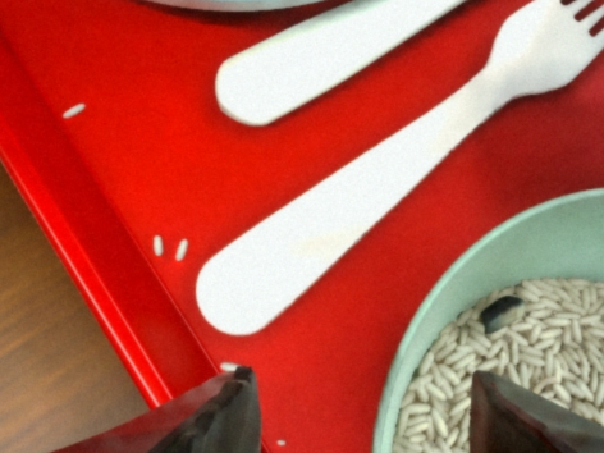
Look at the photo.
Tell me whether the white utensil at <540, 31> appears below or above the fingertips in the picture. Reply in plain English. The white utensil at <540, 31> appears above the fingertips in the picture.
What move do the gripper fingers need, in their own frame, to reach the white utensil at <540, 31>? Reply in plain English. To get to the white utensil at <540, 31>: 0.053 m right, 0.047 m up and 0.119 m forward.
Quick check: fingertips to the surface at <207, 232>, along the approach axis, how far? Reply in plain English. The surface at <207, 232>: 0.084 m.
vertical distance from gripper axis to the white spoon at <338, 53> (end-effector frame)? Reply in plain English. Target offset 0.042 m up.
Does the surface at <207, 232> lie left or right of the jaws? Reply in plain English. From what I can see, left.
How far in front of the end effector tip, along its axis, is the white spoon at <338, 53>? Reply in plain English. Something like 0.109 m.
